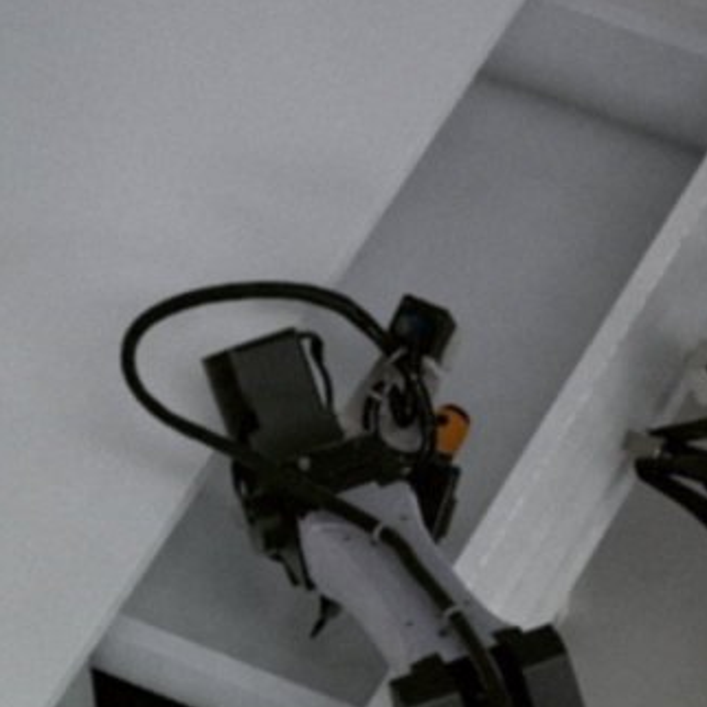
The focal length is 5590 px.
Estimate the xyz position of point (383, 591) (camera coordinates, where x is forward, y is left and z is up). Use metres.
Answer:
(2.924, -0.016, -0.125)

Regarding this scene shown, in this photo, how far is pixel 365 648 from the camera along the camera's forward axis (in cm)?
326.9

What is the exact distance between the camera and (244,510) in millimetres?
3028

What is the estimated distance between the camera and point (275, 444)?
3078mm

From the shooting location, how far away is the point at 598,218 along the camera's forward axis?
347.1cm

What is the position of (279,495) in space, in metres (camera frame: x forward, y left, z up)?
(3.012, 0.040, -0.076)

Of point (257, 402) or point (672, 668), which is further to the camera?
point (672, 668)

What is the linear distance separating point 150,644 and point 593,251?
0.453 m

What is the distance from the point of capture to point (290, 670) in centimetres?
326.1

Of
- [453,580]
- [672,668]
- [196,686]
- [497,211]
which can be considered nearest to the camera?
[453,580]

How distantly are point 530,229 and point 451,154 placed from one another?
0.079 m

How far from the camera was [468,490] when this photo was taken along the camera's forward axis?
3340mm

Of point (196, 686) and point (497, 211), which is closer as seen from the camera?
point (196, 686)

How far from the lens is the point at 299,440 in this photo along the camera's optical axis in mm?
3081

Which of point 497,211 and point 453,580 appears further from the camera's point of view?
point 497,211

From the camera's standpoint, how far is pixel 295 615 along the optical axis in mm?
3286

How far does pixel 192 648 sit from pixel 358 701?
13.2 centimetres

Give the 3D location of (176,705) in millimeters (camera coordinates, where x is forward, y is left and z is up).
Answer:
(3186, 101, -201)

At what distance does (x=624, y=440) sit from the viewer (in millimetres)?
3297

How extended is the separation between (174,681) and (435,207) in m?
0.440

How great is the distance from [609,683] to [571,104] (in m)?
0.614

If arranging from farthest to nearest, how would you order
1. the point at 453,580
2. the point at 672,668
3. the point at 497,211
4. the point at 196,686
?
the point at 672,668 > the point at 497,211 > the point at 196,686 > the point at 453,580

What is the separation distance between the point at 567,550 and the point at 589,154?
333 mm
